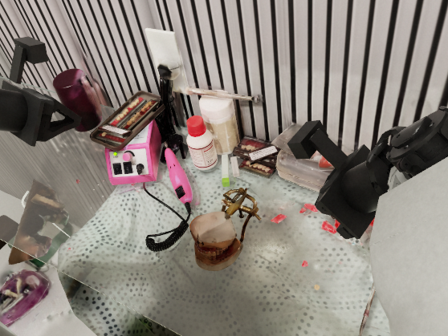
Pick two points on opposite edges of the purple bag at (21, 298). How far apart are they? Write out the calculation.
Actual span ~ 13.7 cm
Edge pixels: (3, 284), (32, 307)
Span in pixels = sqrt((32 - 3)**2 + (307 - 284)**2) = 37 px
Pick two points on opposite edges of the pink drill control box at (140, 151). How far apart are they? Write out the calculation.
Actual span ~ 10.4 cm
Edge pixels: (105, 157), (160, 149)
Span in pixels = sqrt((160 - 105)**2 + (157 - 149)**2) = 56 px
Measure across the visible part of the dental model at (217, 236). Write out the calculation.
Actual span ~ 12.0 cm
Edge pixels: (195, 256), (257, 204)
Span in pixels = sqrt((257 - 195)**2 + (256 - 204)**2) = 81 px
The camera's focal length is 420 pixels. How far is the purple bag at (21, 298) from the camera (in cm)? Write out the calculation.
Distance = focal length * actual span / span in pixels = 420 * 13.7 / 37 = 155.5 cm
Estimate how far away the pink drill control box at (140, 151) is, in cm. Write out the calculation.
Distance = focal length * actual span / span in pixels = 420 * 10.4 / 56 = 78.0 cm
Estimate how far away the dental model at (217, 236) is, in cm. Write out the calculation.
Distance = focal length * actual span / span in pixels = 420 * 12.0 / 81 = 62.2 cm
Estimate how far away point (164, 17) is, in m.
0.677
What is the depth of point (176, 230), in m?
0.665
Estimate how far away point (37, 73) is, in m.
1.003
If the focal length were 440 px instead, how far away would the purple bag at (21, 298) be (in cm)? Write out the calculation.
Distance = focal length * actual span / span in pixels = 440 * 13.7 / 37 = 162.9 cm
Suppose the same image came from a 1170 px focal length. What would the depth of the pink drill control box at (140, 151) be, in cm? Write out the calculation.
Distance = focal length * actual span / span in pixels = 1170 * 10.4 / 56 = 217.3 cm
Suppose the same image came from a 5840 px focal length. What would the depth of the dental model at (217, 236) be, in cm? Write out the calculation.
Distance = focal length * actual span / span in pixels = 5840 * 12.0 / 81 = 865.2 cm
